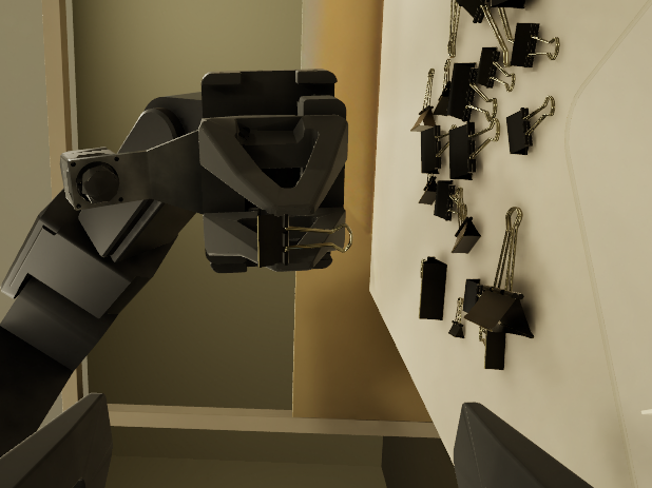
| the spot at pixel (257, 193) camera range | 206 mm |
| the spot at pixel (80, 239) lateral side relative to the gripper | Left |
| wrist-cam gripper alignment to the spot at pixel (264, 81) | Left 9 mm and up 25 mm |
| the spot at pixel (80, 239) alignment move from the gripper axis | Left 162 mm and down 129 mm |
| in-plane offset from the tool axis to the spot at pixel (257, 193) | Left 9 mm and up 2 mm |
